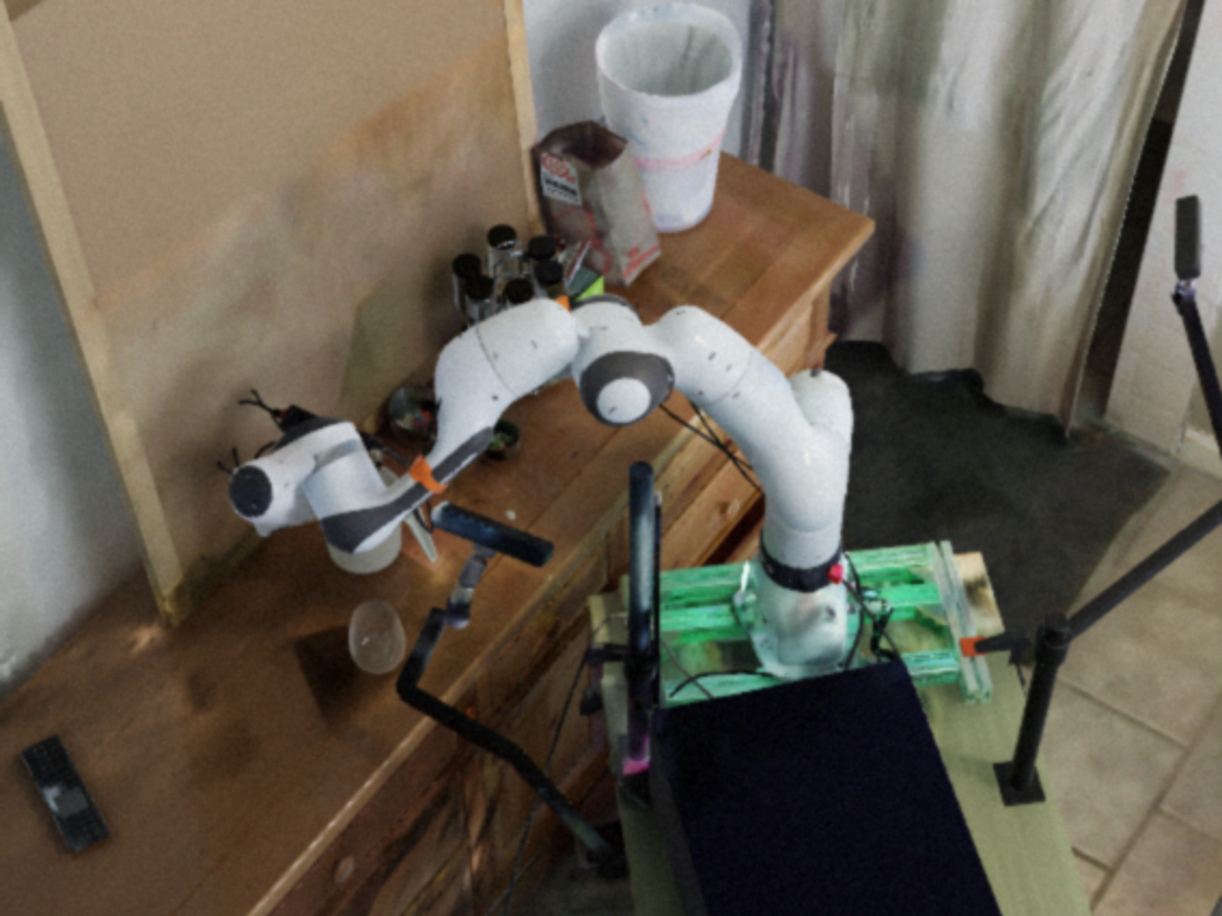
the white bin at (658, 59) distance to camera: 372 centimeters
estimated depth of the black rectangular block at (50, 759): 305 centimeters
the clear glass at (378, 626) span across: 8 centimeters
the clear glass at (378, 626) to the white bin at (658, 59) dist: 110 centimeters
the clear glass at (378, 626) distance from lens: 320 centimeters
